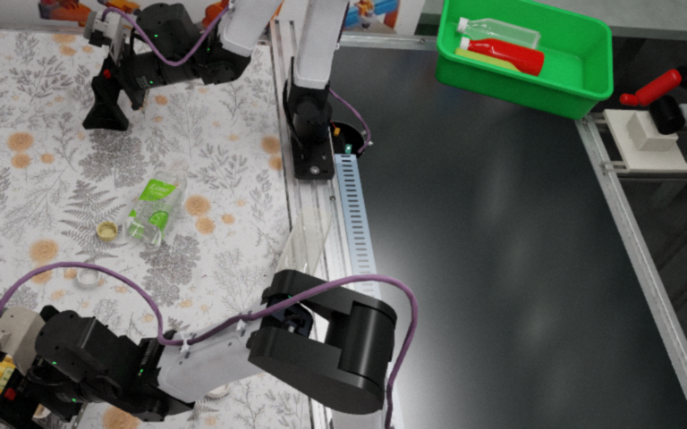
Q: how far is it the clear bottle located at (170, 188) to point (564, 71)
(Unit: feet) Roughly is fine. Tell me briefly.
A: That's roughly 3 ft.
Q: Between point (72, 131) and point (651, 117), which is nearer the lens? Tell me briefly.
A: Point (72, 131) is in front.
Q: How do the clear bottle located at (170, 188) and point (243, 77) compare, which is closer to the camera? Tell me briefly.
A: It's the clear bottle located at (170, 188).
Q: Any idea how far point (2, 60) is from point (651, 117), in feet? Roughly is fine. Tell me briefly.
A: Roughly 4 ft in a straight line.
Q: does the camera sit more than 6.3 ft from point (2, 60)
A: No
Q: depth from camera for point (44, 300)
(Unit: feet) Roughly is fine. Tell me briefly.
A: Around 4 ft.
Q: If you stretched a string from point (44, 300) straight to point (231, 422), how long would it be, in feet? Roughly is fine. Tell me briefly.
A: My estimate is 1 ft.
